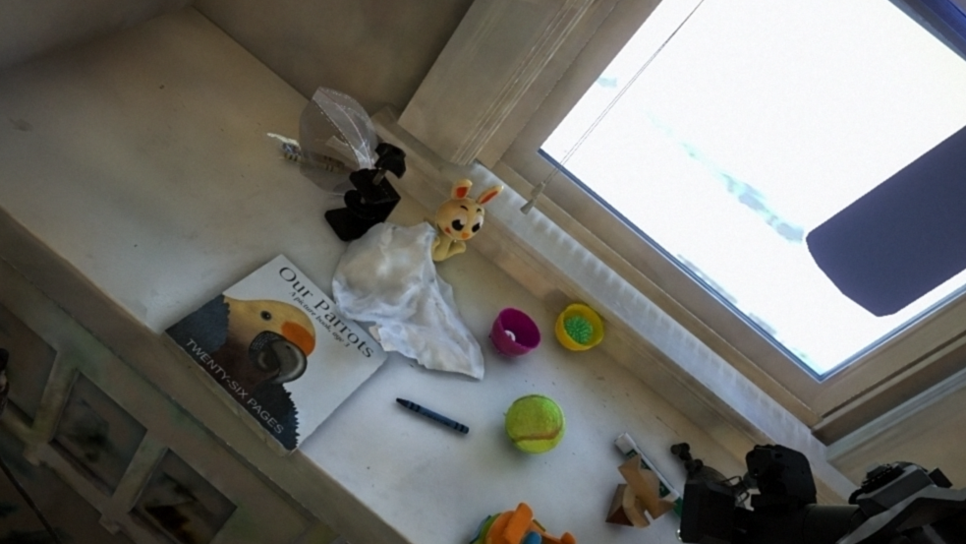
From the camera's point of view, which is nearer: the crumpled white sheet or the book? The book.
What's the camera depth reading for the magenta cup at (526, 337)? 37.9 in.
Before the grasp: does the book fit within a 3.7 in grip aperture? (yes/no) No.
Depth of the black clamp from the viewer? 36.2 in.
